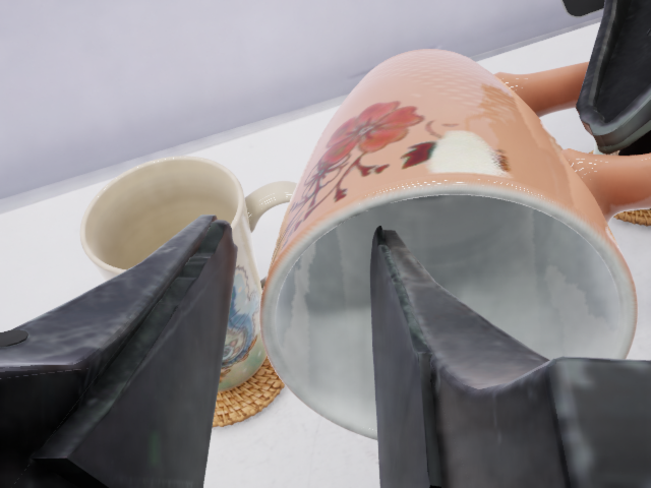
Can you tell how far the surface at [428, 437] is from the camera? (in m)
The surface at [428, 437] sits about 0.081 metres away.
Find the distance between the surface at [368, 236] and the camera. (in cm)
About 22.2 centimetres from the camera.
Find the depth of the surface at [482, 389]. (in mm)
About 62 millimetres from the camera.
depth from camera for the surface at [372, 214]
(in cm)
22.8 centimetres or so.
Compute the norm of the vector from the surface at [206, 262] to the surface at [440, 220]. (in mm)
roughly 124 millimetres
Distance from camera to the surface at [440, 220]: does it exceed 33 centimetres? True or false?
False.
